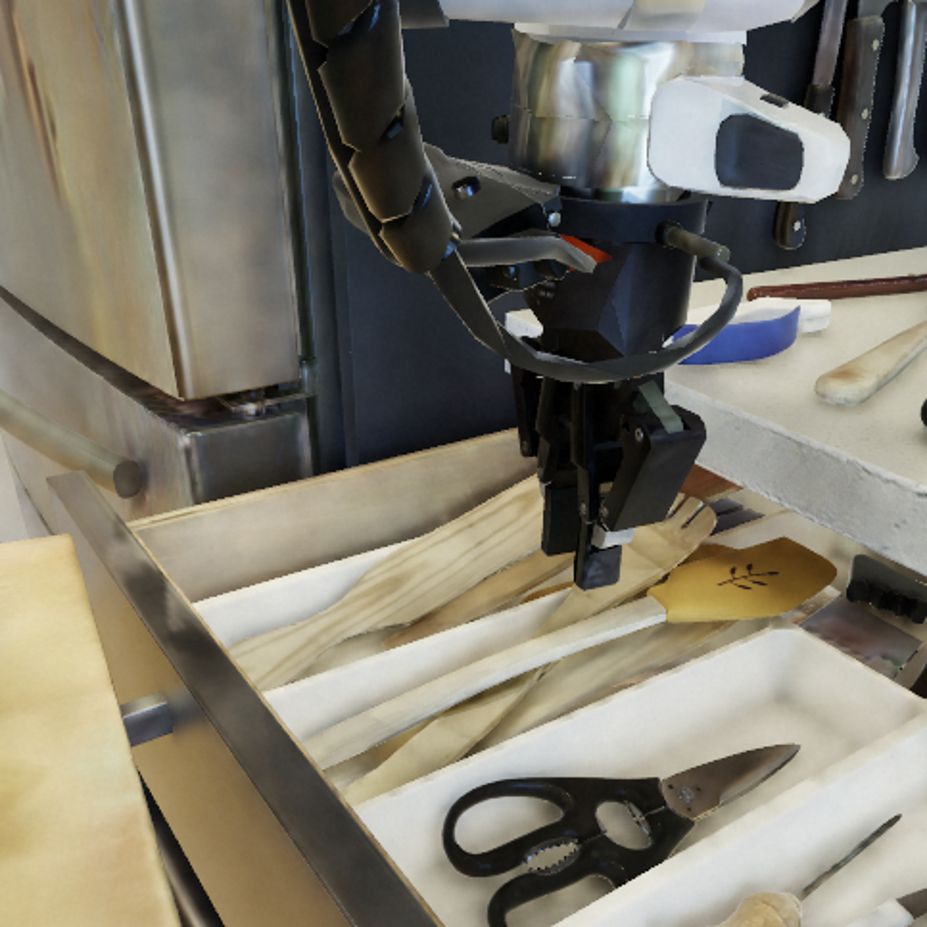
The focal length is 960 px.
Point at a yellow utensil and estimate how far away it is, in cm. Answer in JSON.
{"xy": [736, 584], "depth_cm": 52.4}
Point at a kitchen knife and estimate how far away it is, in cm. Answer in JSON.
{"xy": [903, 148], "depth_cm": 75.3}
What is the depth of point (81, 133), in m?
0.523
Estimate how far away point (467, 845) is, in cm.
43.1
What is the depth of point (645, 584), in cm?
53.8
